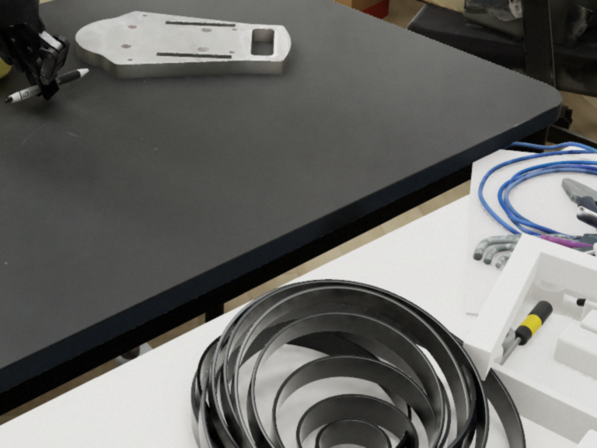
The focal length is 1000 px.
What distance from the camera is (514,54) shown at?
7.473 ft

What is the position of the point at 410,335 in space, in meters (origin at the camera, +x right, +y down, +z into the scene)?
(0.091, 0.091, 0.816)

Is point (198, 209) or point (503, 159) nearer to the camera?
point (198, 209)

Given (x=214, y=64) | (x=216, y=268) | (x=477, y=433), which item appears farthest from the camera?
(x=214, y=64)

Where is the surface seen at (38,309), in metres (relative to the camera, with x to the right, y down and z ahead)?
(-0.223, 0.074, 0.854)

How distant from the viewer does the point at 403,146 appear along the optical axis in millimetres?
1148

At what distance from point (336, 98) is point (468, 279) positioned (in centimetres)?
37.0

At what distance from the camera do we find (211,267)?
92.1 cm

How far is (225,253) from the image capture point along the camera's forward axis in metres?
0.94

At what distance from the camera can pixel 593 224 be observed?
1.00 m

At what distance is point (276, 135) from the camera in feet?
3.79

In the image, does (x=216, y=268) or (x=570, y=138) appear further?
(x=570, y=138)

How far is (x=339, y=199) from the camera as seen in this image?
1.04 m

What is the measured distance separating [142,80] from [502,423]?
685 mm

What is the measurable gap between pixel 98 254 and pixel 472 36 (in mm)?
1573

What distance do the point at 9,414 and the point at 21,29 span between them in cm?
91.6

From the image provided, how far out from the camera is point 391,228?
2.40 metres
